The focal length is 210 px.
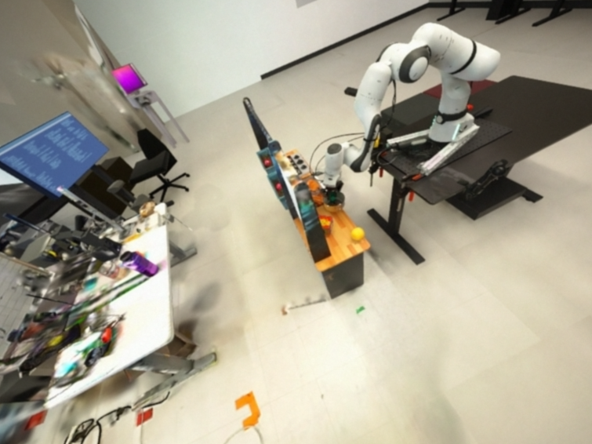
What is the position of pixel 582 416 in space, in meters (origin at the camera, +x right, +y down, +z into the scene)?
(1.273, 0.868, 0.934)

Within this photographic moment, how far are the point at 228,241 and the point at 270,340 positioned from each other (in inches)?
41.28

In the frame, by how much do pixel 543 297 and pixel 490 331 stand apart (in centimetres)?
38.6

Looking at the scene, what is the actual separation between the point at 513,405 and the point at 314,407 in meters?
0.967

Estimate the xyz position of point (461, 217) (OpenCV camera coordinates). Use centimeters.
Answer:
(129.4, -3.2, 165.8)

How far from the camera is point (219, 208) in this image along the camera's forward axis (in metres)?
2.478

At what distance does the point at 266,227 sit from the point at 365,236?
945 mm

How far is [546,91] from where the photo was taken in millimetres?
1263

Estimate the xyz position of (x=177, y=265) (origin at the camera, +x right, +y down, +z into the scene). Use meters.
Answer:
(-1.189, 0.436, 2.082)

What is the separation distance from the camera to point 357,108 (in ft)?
2.929

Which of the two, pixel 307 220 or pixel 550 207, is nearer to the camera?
pixel 307 220

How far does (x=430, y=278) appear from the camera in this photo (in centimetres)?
143.9

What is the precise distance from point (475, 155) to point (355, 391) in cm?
142.3

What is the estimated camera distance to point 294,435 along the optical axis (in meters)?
1.120

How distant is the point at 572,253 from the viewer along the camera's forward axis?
1.327 metres

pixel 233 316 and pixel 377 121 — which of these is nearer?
pixel 377 121

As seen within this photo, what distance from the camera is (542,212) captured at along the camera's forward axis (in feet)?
5.013

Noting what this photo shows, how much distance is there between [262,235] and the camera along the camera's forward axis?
6.724 ft

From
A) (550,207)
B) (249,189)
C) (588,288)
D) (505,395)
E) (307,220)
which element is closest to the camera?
(307,220)

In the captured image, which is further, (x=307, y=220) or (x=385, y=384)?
(x=385, y=384)

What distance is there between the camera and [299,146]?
287.7 cm

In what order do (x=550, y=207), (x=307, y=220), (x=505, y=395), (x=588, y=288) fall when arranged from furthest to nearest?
(x=550, y=207) → (x=588, y=288) → (x=505, y=395) → (x=307, y=220)

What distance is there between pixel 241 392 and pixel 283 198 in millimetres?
1231
